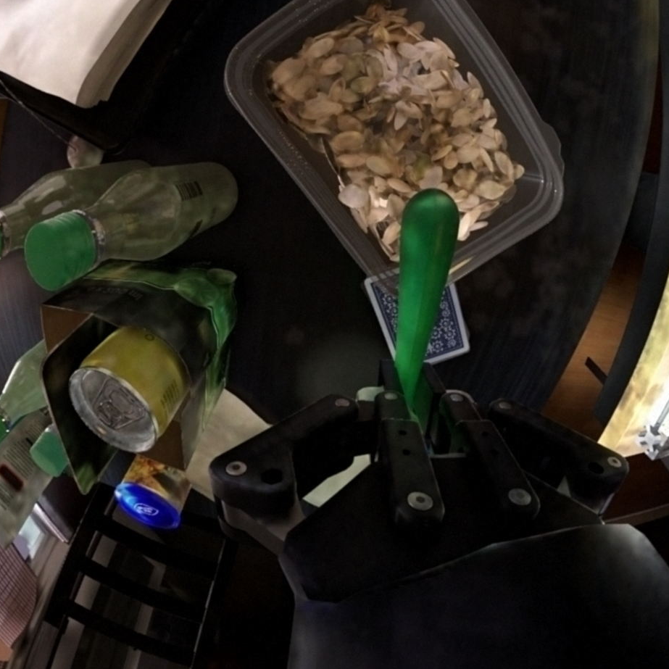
I want to know how far the bottle at (206, 199) is from the camera. approximately 175 millimetres
I want to know how far point (296, 542) is from the camera. approximately 62 millimetres
I want to know how far the ladder back chair at (167, 554) is from the camera. approximately 674 millimetres
I want to know how far the green spoon at (435, 216) is from the camera. approximately 117 millimetres
I want to know how far the black napkin holder tray at (149, 68) is from the camera. approximately 153 millimetres
I want to know how far point (220, 430) is from the camera. approximately 337 millimetres
How distant is the bottle at (206, 199) from the green spoon at (435, 216)? approximately 130 millimetres
